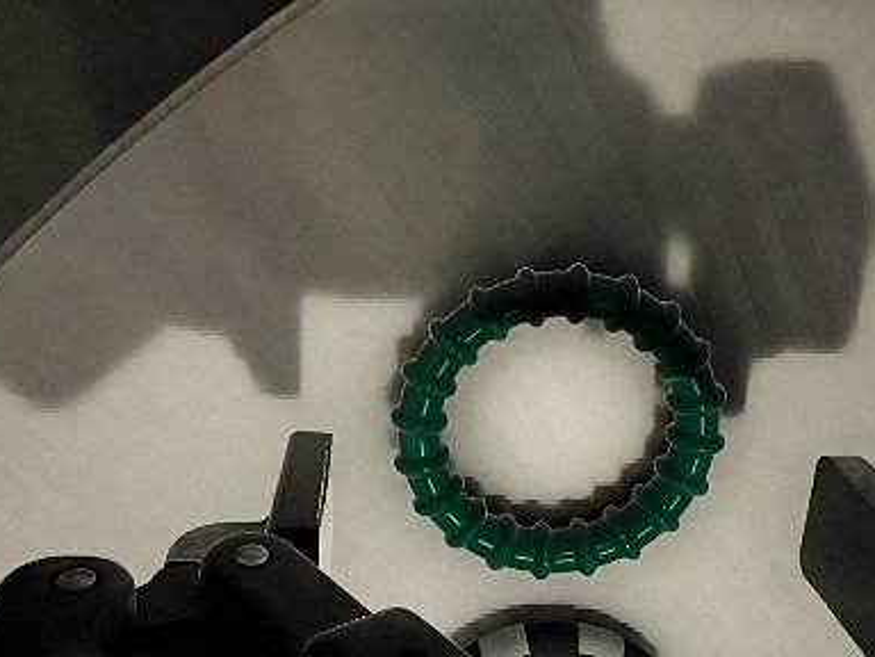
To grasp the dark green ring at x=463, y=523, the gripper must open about 6.0 cm.
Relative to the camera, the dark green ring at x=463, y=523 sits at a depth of 18.8 cm.
